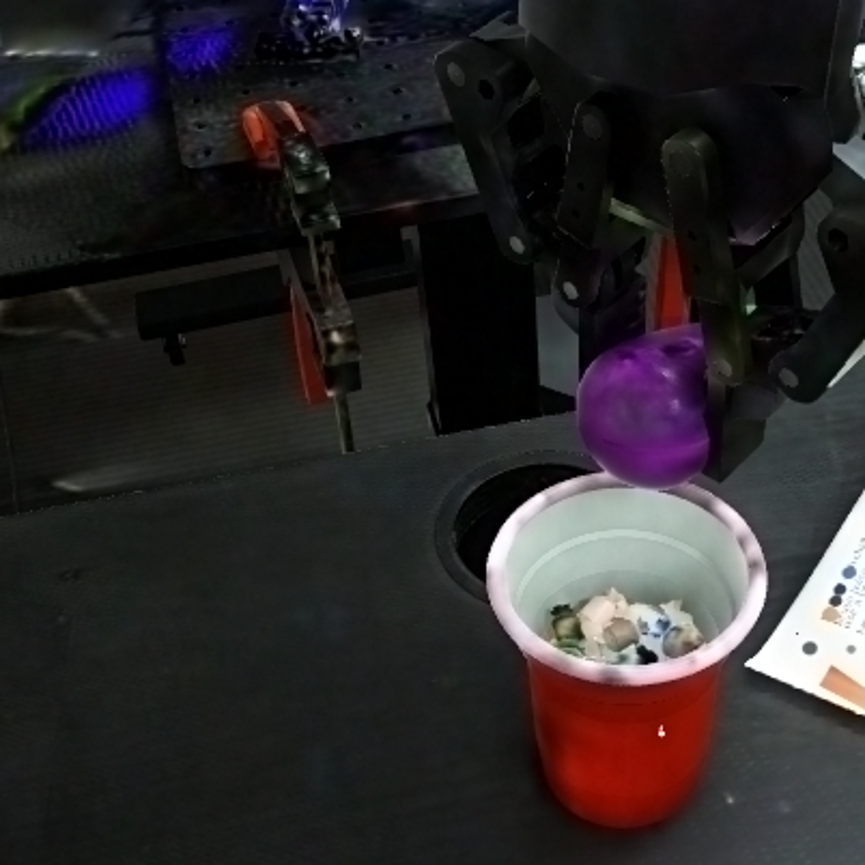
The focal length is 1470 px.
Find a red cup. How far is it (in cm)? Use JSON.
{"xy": [584, 715], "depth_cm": 43.2}
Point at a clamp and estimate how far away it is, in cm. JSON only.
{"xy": [302, 160], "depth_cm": 66.3}
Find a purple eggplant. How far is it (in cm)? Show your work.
Position in the image: (648, 446)
Edge pixels: (640, 336), (645, 490)
Span in the image = √((645 - 640)² + (490 - 336)²) = 154 px
Physical span ≈ 4.1 cm
Distance from the camera = focal length × physical span / span in the image = 1470 × 4.1 / 154 = 39.1 cm
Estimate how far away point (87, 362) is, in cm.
184.0
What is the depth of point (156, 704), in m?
0.527
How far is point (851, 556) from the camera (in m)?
0.528
